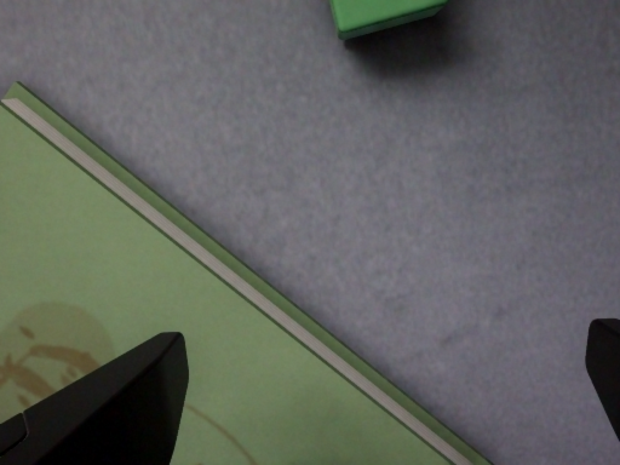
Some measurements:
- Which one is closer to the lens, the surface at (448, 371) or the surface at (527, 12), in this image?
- Looking at the surface at (448, 371) and the surface at (527, 12), the camera sits closer to the surface at (527, 12).
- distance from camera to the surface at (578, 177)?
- In this image, the depth of the surface at (578, 177) is roughly 16.2 cm.
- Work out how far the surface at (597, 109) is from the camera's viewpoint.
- The surface at (597, 109) appears at a camera distance of 15.8 cm.
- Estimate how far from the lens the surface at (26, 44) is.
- The range from the camera to the surface at (26, 44) is 16.0 cm.
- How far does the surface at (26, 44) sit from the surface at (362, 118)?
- The real-world distance between the surface at (362, 118) and the surface at (26, 44) is approximately 9.6 cm.
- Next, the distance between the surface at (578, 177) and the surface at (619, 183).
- The distance separating the surface at (578, 177) and the surface at (619, 183) is roughly 1.2 cm.
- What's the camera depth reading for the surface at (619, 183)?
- The range from the camera to the surface at (619, 183) is 16.2 cm.
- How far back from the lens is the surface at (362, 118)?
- The depth of the surface at (362, 118) is 16.1 cm.
